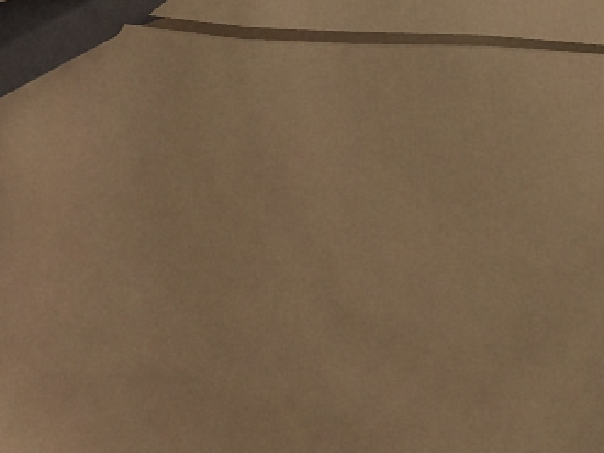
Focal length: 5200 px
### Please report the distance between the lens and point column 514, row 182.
roughly 71.2 cm

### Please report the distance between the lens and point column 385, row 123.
roughly 70.4 cm

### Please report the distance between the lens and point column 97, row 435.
roughly 77.3 cm

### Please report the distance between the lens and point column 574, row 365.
roughly 74.0 cm

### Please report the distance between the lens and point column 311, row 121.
roughly 70.5 cm

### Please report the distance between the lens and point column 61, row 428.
roughly 77.2 cm

